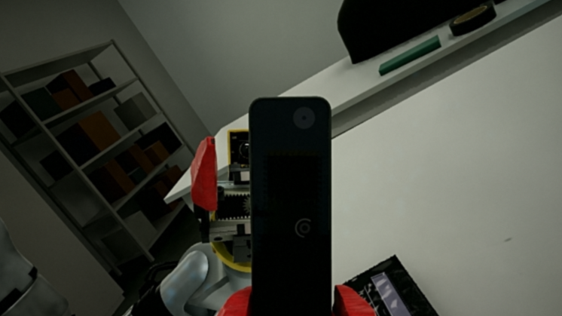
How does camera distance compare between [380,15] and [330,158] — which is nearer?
[330,158]

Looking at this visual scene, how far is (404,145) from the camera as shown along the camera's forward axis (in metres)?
0.597

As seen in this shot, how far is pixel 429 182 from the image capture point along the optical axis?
1.552 ft

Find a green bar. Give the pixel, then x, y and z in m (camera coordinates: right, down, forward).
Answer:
(421,49), at (0.302, -0.233, 0.865)

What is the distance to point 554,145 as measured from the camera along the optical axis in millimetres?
405

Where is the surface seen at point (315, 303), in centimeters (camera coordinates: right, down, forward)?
(1.2, 5.0, 13.9)

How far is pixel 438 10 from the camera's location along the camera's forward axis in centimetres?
101.5

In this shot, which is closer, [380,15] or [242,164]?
[242,164]

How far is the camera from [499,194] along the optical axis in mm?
386

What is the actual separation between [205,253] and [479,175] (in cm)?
29.7

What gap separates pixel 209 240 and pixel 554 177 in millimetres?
313

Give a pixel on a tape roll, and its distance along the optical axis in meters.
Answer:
(480, 16), 0.812 meters

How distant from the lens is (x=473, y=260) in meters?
0.332

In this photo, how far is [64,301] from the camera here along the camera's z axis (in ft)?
1.220

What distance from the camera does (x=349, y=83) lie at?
1.033 meters

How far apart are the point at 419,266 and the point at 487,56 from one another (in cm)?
53.1

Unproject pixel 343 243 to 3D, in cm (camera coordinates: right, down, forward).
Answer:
(7.2, 9.7, 46.1)

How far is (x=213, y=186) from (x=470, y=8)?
100.7 centimetres

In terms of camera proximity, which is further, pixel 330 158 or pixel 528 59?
pixel 528 59
